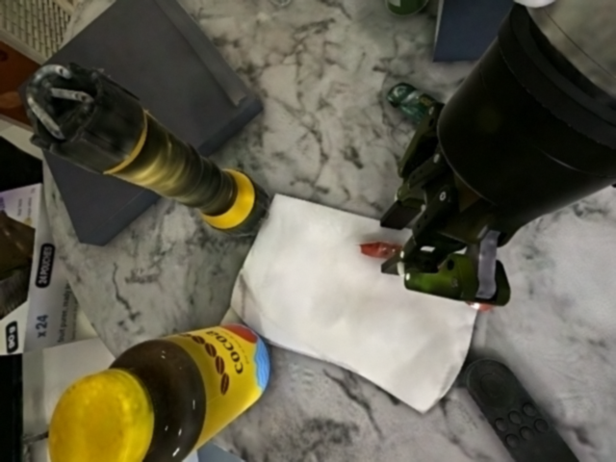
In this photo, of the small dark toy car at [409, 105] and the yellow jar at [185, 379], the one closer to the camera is the yellow jar.
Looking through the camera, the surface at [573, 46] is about 76 mm away.
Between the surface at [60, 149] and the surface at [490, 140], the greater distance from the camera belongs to the surface at [60, 149].
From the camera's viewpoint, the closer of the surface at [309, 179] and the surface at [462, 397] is the surface at [462, 397].
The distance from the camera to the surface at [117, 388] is 152 mm.
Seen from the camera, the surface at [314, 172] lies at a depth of 321 mm.
